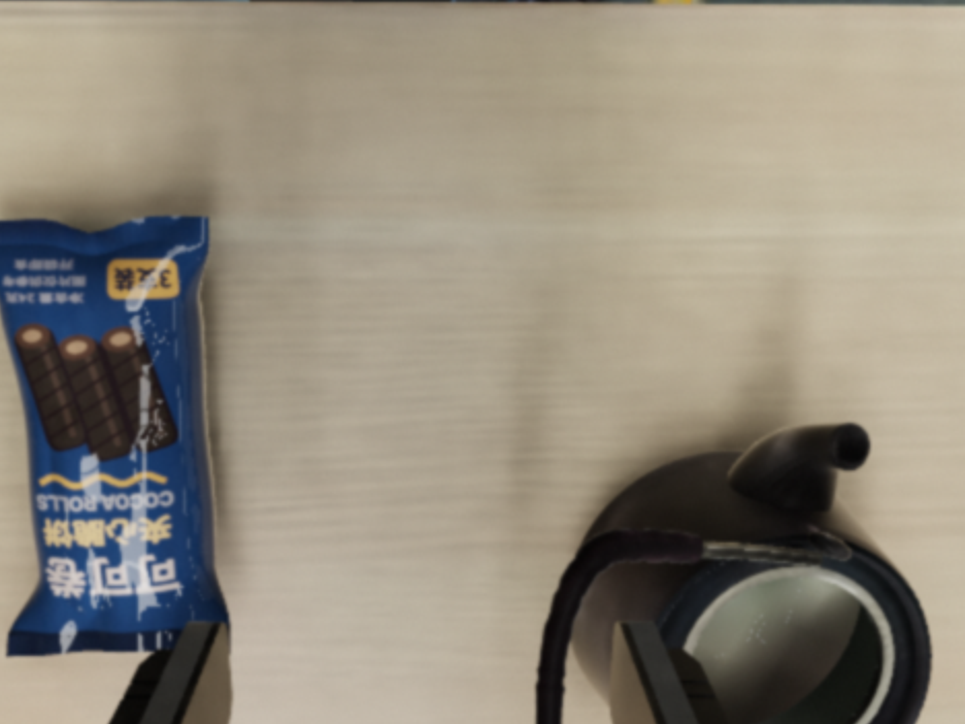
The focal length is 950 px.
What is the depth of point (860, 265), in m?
0.281
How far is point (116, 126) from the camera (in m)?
0.257
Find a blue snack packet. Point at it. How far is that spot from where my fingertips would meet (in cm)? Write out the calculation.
Where the fingertips would meet: pixel (420, 656), depth ≈ 18.8 cm
Blue snack packet: pixel (145, 533), depth ≈ 25.3 cm
Forward = object depth - fingertip depth = 25.3 - 18.8 = 6.5 cm
Right of the fingertips ≈ -7.4 cm
Down from the fingertips ≈ -1.7 cm
Total distance = √(forward² + right² + down²) = √(6.5² + (-7.4)² + (-1.7)²) = 10.0 cm
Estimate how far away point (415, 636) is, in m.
0.297
